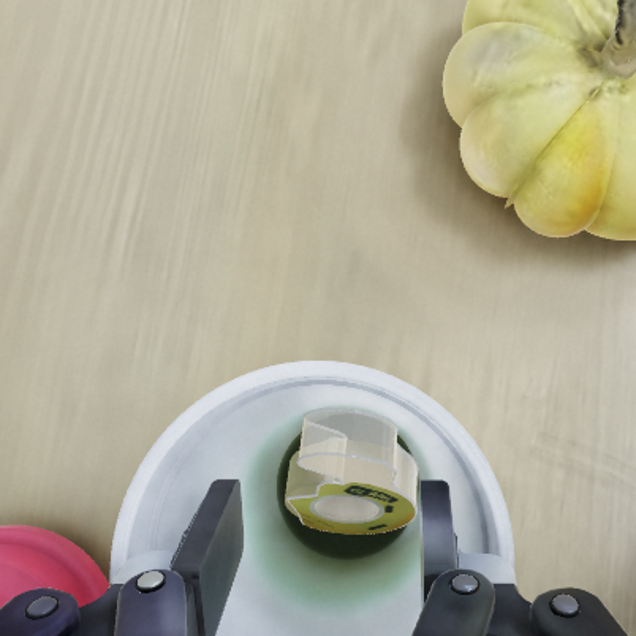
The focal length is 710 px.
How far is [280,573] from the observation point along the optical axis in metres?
0.264

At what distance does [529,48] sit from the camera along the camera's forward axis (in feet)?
0.886

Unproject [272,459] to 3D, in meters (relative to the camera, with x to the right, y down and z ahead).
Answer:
(-0.017, 0.057, 0.295)

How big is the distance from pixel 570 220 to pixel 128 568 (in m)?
0.208

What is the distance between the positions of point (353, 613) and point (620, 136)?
202 mm

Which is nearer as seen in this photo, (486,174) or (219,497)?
(219,497)

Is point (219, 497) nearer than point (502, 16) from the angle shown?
Yes

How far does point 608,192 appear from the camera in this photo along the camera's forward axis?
0.883 ft

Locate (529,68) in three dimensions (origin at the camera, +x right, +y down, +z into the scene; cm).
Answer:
(8.4, -9.9, 27.0)

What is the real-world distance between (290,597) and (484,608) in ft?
0.438

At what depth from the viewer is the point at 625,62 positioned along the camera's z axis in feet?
0.860

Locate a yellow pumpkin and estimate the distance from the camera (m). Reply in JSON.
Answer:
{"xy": [571, 94], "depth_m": 0.268}

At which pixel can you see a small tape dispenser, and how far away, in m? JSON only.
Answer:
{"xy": [363, 477], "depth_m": 0.256}

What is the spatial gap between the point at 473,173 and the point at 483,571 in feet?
0.628

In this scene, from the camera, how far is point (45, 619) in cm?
13.5

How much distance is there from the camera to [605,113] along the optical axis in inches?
10.47

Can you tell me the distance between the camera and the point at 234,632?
0.204m

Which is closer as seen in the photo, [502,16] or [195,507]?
[195,507]

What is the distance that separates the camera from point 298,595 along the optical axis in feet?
0.831
